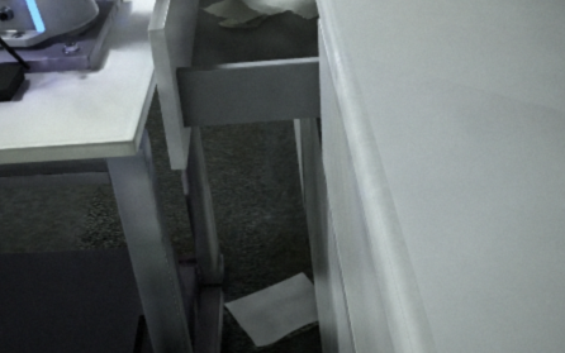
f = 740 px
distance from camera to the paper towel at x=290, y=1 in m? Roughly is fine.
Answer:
1.13 m
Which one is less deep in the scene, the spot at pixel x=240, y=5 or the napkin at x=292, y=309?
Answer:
the spot at pixel x=240, y=5
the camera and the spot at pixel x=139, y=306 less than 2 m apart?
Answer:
yes
